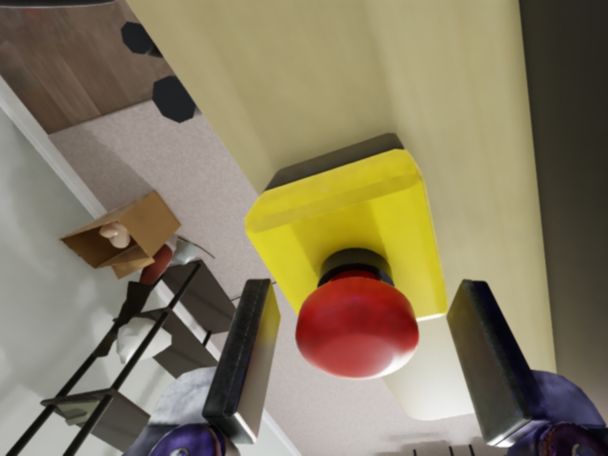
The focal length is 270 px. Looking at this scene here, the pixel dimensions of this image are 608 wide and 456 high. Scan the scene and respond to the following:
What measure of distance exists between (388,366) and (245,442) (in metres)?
0.042

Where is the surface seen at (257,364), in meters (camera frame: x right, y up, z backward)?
(-0.011, -0.035, -0.072)

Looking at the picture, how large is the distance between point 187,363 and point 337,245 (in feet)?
5.778

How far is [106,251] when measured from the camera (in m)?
1.469

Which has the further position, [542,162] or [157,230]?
[157,230]

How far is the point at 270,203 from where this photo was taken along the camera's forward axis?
10.4 centimetres

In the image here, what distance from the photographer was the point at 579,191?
96 millimetres

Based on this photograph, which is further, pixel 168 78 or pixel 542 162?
pixel 168 78

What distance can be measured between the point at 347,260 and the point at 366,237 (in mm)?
11

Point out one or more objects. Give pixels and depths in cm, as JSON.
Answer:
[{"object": "open carton", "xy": [131, 233], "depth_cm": 127.0}, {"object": "emergency stop button", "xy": [328, 248], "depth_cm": 10.0}]

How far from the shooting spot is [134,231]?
1283 mm

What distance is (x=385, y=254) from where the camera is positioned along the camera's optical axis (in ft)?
0.321

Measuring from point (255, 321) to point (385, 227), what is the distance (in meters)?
0.051

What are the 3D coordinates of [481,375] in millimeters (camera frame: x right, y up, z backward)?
(46, -38, -64)

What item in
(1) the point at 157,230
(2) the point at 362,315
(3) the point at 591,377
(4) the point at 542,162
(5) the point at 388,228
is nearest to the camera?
(2) the point at 362,315

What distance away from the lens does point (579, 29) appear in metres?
0.071

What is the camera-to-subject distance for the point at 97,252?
1431mm

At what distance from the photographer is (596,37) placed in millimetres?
66
